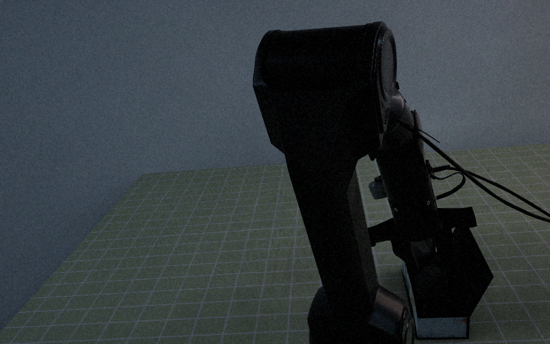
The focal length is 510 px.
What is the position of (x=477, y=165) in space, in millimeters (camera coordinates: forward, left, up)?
(1192, -474, 16)

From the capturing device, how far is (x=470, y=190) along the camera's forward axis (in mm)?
1071

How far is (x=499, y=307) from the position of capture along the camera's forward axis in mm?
716

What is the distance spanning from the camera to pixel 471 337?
66.7 centimetres

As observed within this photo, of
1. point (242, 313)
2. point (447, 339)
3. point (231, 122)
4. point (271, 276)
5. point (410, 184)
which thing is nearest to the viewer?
point (410, 184)

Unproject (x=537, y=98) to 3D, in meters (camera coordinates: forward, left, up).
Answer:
(1.230, -0.635, 0.179)

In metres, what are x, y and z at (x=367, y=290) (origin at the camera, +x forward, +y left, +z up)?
(0.453, -0.083, -0.106)

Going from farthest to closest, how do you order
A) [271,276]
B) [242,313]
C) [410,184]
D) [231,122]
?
[231,122] > [271,276] > [242,313] > [410,184]

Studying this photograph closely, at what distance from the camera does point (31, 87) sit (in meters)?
1.352

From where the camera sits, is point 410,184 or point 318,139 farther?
point 410,184

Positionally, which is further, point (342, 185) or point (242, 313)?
point (242, 313)

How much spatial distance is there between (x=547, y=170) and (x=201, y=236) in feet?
2.521

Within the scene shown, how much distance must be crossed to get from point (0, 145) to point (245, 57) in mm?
745

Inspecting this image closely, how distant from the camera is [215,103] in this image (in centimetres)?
131.7

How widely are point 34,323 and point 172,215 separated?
1.266 feet

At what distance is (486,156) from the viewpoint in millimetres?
1233

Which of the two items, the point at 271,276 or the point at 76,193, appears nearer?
the point at 271,276

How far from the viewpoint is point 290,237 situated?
97.6 centimetres

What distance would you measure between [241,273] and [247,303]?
89mm

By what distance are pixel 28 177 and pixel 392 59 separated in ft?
4.396

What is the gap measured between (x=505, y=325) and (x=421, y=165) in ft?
0.848

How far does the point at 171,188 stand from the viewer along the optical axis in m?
1.284

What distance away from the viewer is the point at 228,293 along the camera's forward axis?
32.47 inches
